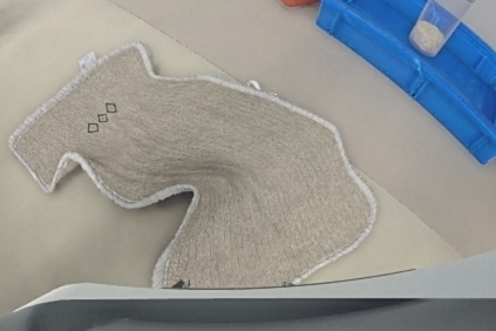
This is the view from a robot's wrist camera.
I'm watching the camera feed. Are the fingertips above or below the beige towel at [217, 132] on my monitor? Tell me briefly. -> In the photo, the fingertips are below the beige towel at [217, 132].
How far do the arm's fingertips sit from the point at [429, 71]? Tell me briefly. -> It measures 14.1 in.
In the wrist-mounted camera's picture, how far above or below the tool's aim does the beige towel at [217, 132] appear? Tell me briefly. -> 0.7 in up relative to the gripper axis.
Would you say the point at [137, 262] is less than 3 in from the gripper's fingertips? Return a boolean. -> false
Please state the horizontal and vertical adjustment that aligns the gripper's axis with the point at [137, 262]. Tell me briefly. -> The gripper should go 3.0 in left and 3.0 in down.
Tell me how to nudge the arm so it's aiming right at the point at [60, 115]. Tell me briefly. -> 7.0 in left and 1.3 in up should do it.
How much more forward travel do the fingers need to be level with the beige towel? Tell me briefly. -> The beige towel: 7.4 in.
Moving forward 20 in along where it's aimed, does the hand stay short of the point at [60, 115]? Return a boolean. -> false
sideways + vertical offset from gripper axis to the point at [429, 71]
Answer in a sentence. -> It's 10.3 in right and 3.5 in up in the gripper's frame.
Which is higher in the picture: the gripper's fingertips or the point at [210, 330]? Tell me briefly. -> The gripper's fingertips are higher in the picture.
